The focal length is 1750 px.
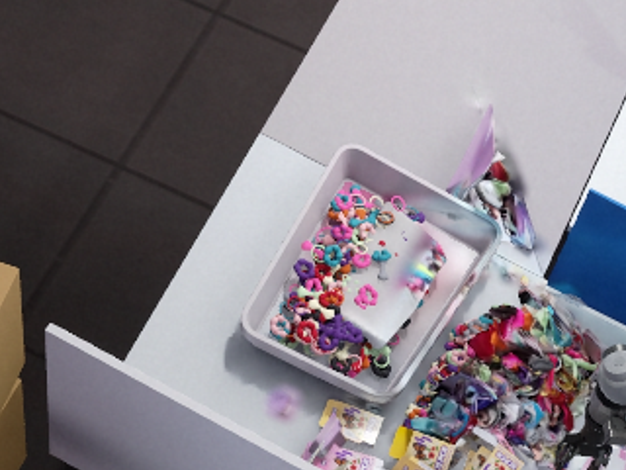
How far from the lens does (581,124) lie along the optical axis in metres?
4.053

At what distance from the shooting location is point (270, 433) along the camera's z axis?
11.675ft

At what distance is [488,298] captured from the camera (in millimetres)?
3781

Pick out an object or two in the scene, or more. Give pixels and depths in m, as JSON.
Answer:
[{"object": "purple wedge", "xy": [464, 177], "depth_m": 3.839}]

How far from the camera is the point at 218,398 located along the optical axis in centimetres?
358.6

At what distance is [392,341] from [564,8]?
40.57 inches

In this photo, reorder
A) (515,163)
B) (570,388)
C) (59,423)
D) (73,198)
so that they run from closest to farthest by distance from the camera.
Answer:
1. (59,423)
2. (570,388)
3. (515,163)
4. (73,198)

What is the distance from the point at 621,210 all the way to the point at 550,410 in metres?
0.436

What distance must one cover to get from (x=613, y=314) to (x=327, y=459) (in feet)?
2.388

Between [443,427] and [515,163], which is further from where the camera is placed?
[515,163]

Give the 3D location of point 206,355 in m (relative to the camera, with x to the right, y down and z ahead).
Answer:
(-0.221, 0.249, 3.634)

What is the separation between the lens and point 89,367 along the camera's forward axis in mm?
3068

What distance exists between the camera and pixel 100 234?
461.5cm

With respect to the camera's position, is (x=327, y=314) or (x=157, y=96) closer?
(x=327, y=314)

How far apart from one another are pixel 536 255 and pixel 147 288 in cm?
115.5

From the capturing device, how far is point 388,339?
3625mm

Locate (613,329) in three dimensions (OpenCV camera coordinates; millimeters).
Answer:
(644, 203, 3776)

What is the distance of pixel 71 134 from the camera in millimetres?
4768
